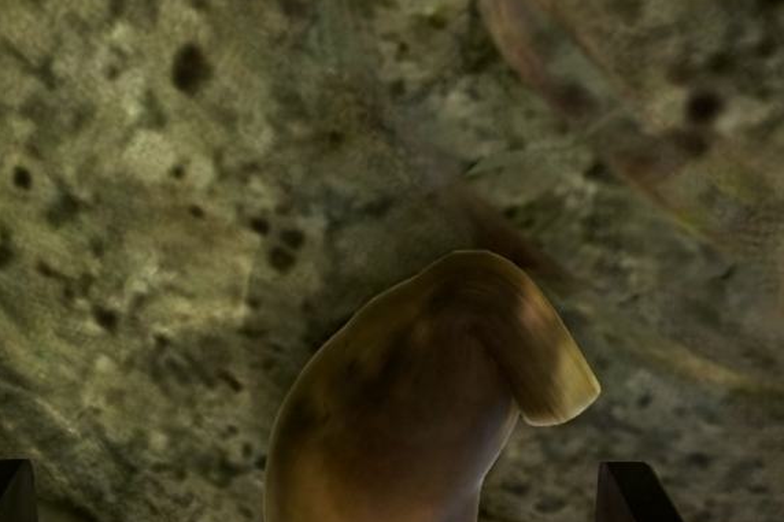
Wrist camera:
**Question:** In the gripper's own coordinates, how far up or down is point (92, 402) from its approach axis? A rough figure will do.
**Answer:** 3 cm down

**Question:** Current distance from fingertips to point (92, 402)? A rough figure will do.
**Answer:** around 10 cm

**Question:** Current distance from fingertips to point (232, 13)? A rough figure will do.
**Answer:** around 8 cm

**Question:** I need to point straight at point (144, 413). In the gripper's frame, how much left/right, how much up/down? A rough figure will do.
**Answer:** 4 cm left, 3 cm down

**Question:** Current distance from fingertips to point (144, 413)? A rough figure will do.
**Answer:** around 9 cm

